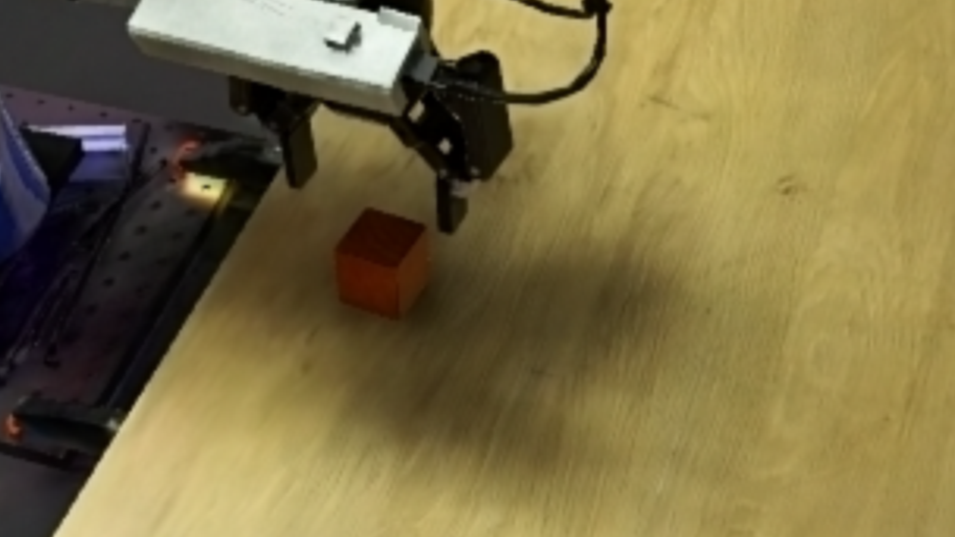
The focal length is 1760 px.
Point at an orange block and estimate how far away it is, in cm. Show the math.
Pixel: (391, 259)
Opposite edges: (366, 310), (397, 217)
Span in the image = √((397 − 366)² + (310 − 217)²) = 98 px
Real span ≈ 5.4 cm
Distance from the camera = focal length × real span ÷ span in the image = 1760 × 5.4 ÷ 98 = 97.0 cm
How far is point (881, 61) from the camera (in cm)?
108.9
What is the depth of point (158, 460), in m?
0.917
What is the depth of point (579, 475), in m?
0.889
